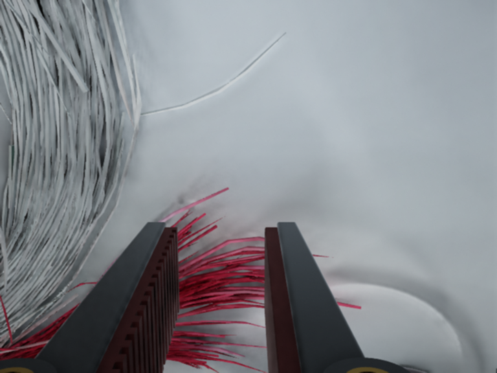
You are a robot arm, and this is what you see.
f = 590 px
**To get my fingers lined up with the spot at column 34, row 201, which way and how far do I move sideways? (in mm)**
Something like 74 millimeters to the left.

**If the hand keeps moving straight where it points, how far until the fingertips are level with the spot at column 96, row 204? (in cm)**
Approx. 8.6 centimeters.

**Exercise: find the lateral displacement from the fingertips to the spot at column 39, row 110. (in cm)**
Should be 6.3 centimeters to the left.

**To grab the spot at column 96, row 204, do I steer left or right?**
That's left.

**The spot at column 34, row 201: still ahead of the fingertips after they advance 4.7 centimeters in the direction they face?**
Yep.

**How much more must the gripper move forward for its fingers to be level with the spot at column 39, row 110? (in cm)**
I'd say 6.4 centimeters.

